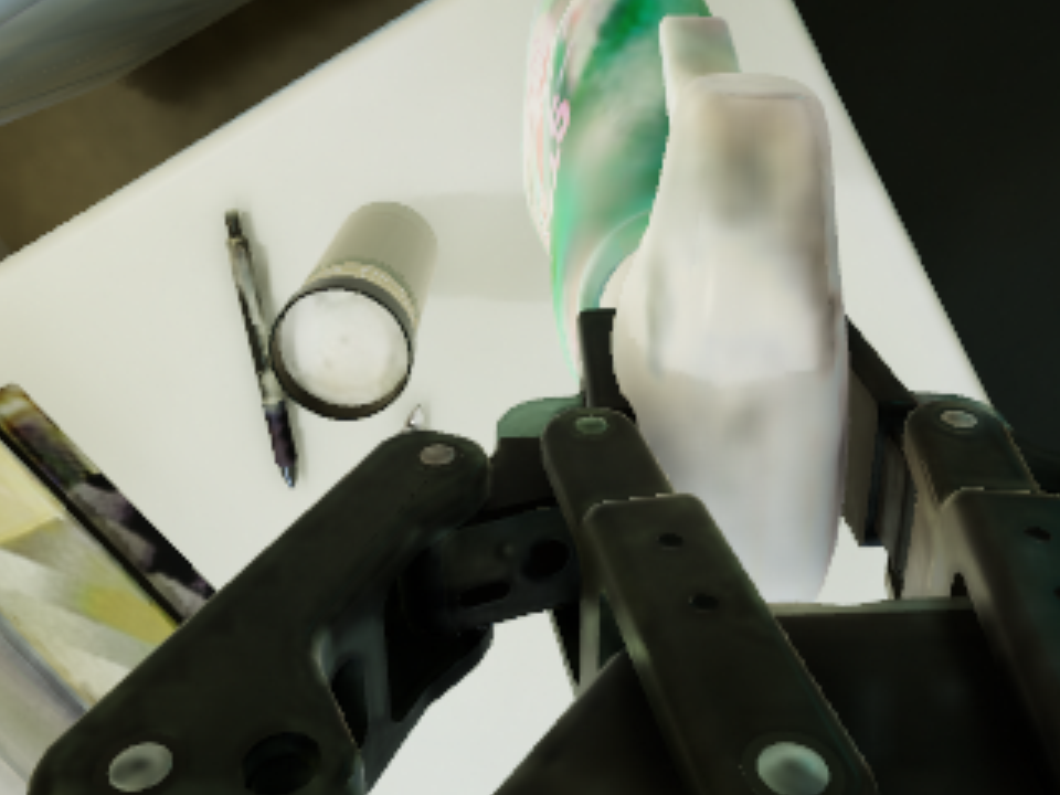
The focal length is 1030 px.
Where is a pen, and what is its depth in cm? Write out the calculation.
Pixel: (256, 313)
Endpoints: (229, 208), (293, 489)
Span in the image = sqrt((293 - 229)^2 + (489 - 208)^2) = 288 px
True span: about 14.2 cm
Depth = focal length * true span / span in the image = 1030 * 14.2 / 288 = 50.8 cm
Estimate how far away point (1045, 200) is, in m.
1.472
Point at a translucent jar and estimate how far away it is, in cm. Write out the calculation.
Pixel: (389, 260)
Endpoints: (335, 234), (432, 281)
Span in the image = sqrt((432 - 335)^2 + (281 - 234)^2) = 108 px
True span: about 4.5 cm
Depth = focal length * true span / span in the image = 1030 * 4.5 / 108 = 42.9 cm
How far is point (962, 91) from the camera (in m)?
1.415
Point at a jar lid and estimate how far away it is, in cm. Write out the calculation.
Pixel: (313, 342)
Endpoints: (278, 315), (408, 380)
Span in the image = sqrt((408 - 278)^2 + (380 - 315)^2) = 145 px
True span: about 5.2 cm
Depth = focal length * true span / span in the image = 1030 * 5.2 / 145 = 36.9 cm
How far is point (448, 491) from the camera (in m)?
0.111
